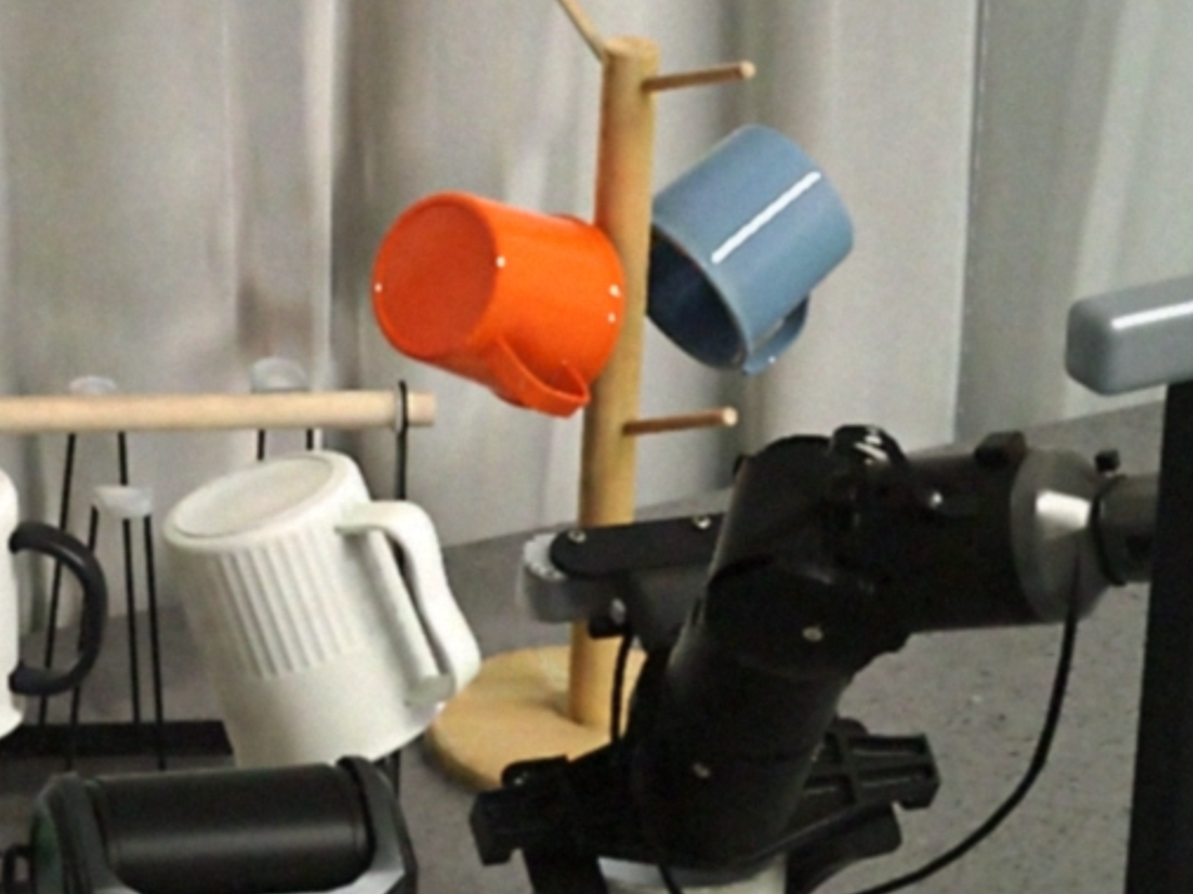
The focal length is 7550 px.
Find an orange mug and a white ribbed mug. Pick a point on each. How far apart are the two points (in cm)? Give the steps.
Orange mug: pixel (491, 258), depth ≈ 276.0 cm
White ribbed mug: pixel (295, 645), depth ≈ 270.6 cm
Offset in the image plane ≈ 15.6 cm
Depth offset = 276.0 - 270.6 = 5.4 cm
Straight-line distance = √(offset in the image plane² + depth offset²) = √(15.6² + 5.4²) = 16.5 cm
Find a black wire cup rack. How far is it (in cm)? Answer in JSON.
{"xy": [281, 390], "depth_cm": 281.4}
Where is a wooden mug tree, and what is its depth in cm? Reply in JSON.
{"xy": [621, 378], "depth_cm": 283.2}
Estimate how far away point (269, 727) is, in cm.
272.0
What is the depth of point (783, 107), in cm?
307.6
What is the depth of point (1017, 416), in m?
3.229
